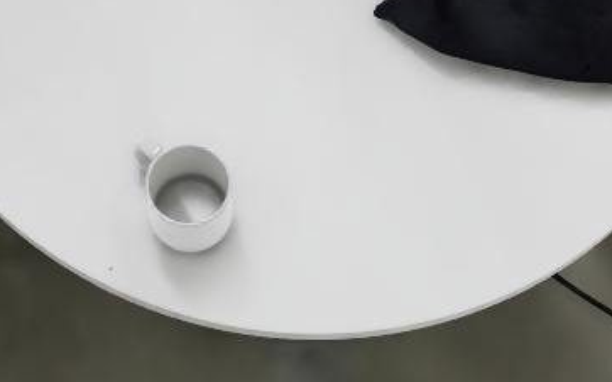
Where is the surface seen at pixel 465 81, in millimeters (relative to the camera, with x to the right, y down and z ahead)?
(162, -111, 1798)

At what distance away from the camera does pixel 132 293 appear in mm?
1722

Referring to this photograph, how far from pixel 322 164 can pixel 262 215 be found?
0.079 m

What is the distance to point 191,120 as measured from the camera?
1.775 meters

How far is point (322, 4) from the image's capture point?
1816mm

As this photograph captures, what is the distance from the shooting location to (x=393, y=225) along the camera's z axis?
1751 mm

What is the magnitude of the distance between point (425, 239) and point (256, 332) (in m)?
0.190

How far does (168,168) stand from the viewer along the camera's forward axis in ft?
5.601

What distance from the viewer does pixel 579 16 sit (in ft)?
5.807

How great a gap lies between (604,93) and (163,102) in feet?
1.465

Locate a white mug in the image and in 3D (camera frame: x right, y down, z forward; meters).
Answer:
(188, 191), at (-0.116, 0.001, 1.745)

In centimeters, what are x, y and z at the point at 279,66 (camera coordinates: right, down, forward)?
(-2.7, -12.6, 179.5)

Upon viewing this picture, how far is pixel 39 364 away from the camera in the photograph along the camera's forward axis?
2.447m

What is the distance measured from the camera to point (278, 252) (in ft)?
5.705
